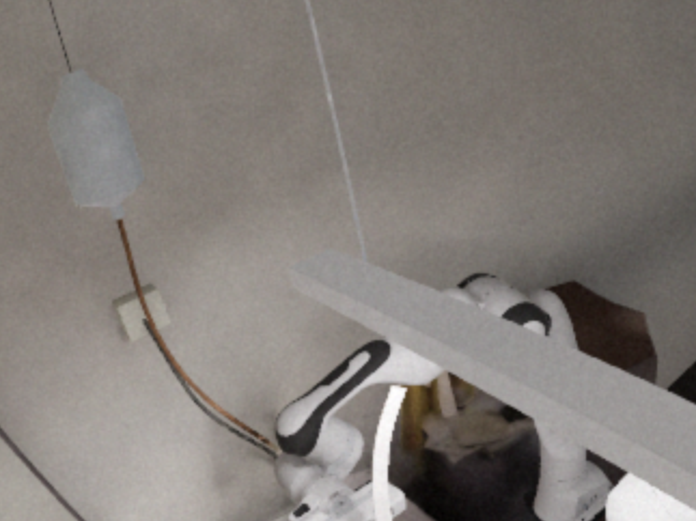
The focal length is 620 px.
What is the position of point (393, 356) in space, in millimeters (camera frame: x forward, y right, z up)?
(1028, 77, -161)

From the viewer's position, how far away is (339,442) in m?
1.043

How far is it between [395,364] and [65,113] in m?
0.716

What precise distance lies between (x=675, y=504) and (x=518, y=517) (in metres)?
1.441

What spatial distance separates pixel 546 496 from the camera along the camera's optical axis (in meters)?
1.351

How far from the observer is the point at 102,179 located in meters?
1.015

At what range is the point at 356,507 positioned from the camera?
0.983 metres

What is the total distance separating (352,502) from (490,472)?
35.76 inches

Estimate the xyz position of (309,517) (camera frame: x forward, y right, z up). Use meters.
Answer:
(0.964, -0.063, -0.429)

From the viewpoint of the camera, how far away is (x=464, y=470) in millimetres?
1717

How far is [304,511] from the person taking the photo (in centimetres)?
97.3

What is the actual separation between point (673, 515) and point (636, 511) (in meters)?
0.045

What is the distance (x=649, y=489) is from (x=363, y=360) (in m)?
0.535

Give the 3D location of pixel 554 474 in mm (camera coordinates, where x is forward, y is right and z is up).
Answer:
(1306, 485, -482)

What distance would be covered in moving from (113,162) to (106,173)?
0.072 feet

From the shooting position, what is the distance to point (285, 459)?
109.9 cm

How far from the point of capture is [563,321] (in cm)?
112.4

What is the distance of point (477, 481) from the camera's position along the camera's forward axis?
1740 mm
